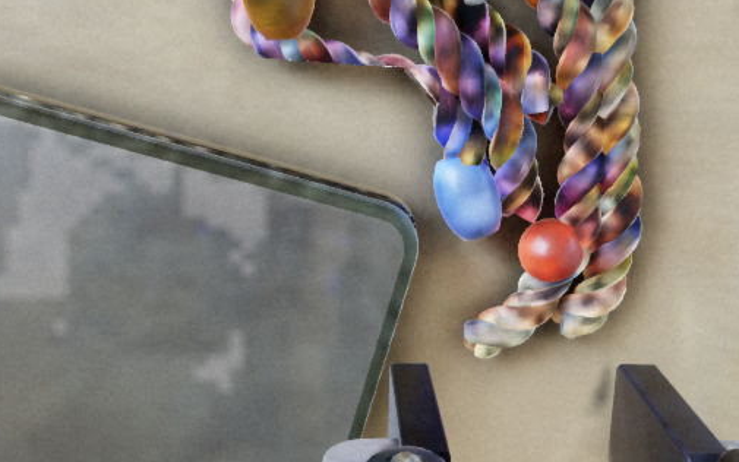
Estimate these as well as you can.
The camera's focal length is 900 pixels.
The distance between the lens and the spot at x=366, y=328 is 212 mm.
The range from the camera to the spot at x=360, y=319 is 212 mm.
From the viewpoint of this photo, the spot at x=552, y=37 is 211 mm away.
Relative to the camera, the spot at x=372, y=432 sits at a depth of 239 mm.
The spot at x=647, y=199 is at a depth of 227 mm.
